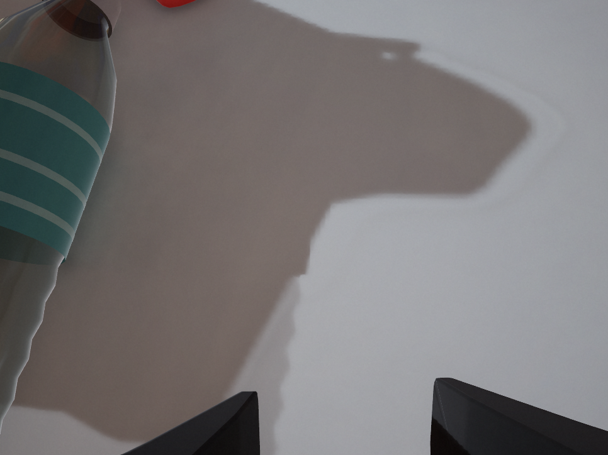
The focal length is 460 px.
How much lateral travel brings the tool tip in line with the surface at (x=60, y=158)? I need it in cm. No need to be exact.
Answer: left 10
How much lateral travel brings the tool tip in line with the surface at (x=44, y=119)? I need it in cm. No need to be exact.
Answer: left 10
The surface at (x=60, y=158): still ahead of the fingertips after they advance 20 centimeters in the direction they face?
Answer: No
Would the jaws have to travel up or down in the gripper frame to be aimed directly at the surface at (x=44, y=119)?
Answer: up
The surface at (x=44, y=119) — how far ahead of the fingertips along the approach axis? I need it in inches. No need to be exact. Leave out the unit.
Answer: 4
